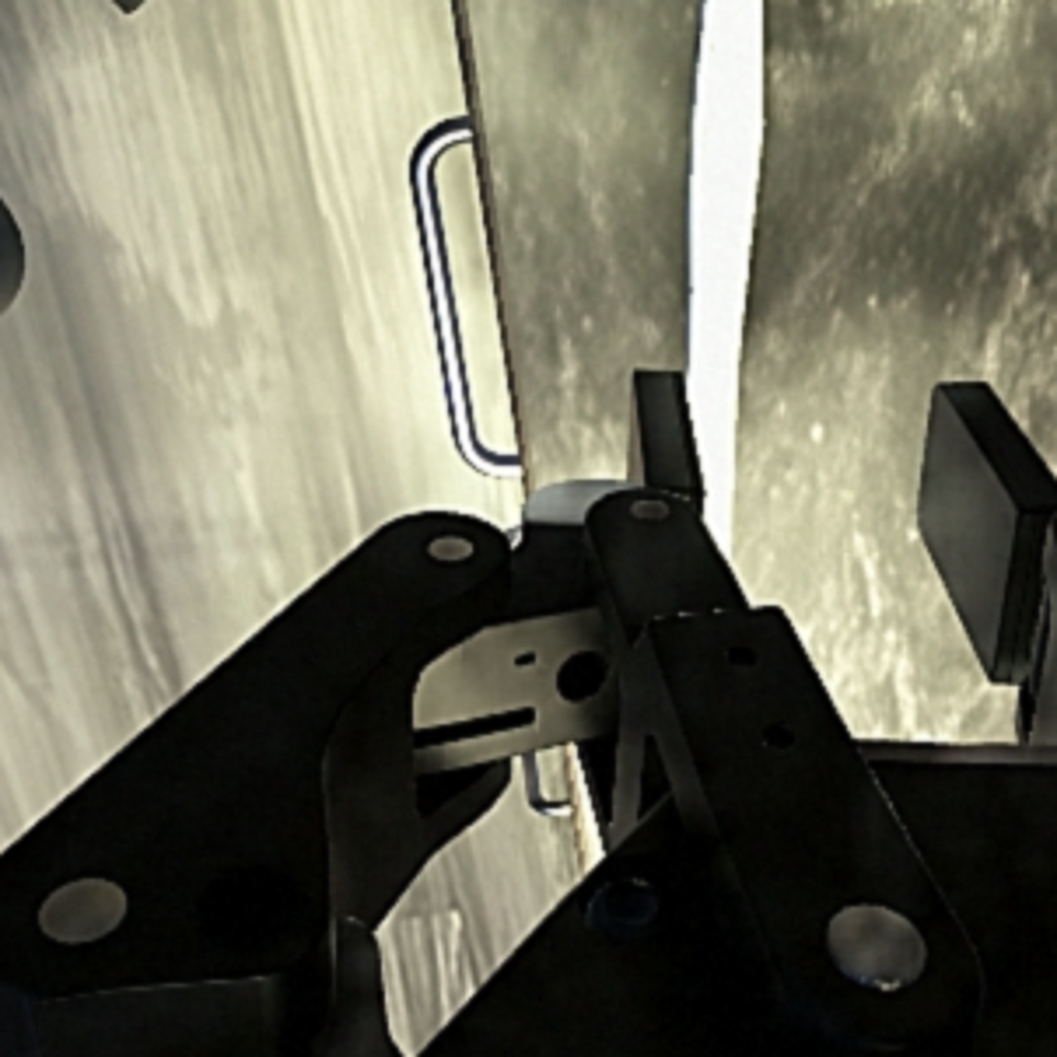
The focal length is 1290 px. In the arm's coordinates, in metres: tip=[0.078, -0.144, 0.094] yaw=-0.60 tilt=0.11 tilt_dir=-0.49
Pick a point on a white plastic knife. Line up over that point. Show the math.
White plastic knife: at (719, 330)
Going straight down, the gripper lands at: (708, 296)
Error right in the image ≈ 0.003 m
Error up in the image ≈ -0.006 m
Image right, in the arm's axes = (cos(yaw), sin(yaw)) = (cos(-0.60), sin(-0.60)) = (0.825, -0.565)
Image up, in the arm's axes = (-sin(yaw), cos(yaw)) = (0.565, 0.825)
Move = error right · image right + error up · image up = 0.003 · (0.825, -0.565) + (-0.006) · (0.565, 0.825) = (-0.001, -0.007) m
Target = tip + move = (0.078, -0.144) + (-0.001, -0.007) = (0.077, -0.151) m
Length of the move = √((-0.001)² + (-0.007)²) = 0.007 m
Lined up before moving (within 0.02 m)? 0.007 < 0.02, so yes
